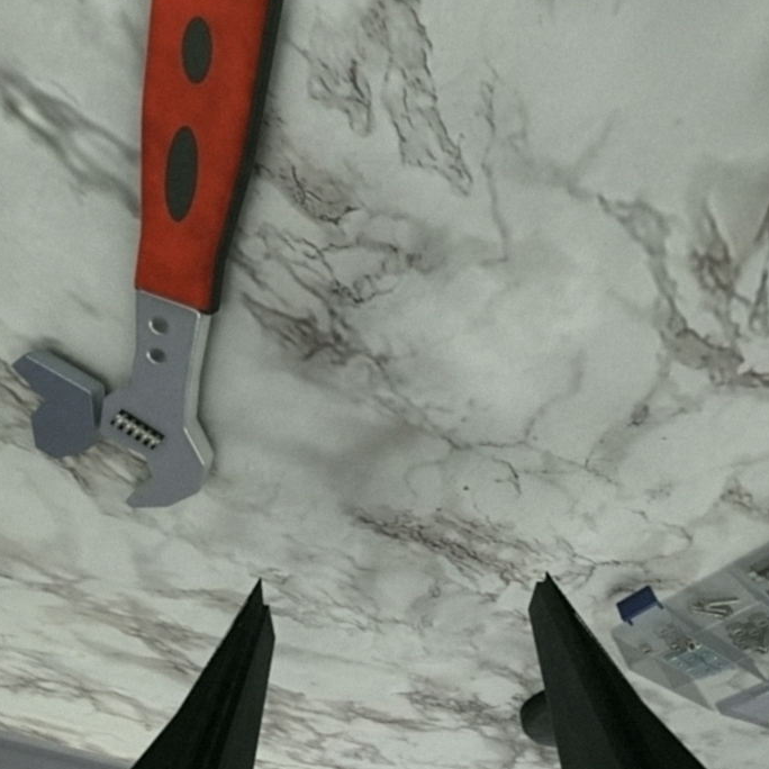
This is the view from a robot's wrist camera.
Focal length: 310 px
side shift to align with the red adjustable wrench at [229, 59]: left 2.0 in
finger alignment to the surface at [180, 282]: left 3.2 in, up 3.4 in
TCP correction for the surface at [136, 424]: left 4.8 in, up 0.9 in
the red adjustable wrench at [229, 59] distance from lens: 3.6 in
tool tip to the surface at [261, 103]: 6.2 in
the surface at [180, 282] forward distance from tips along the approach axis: 2.1 in
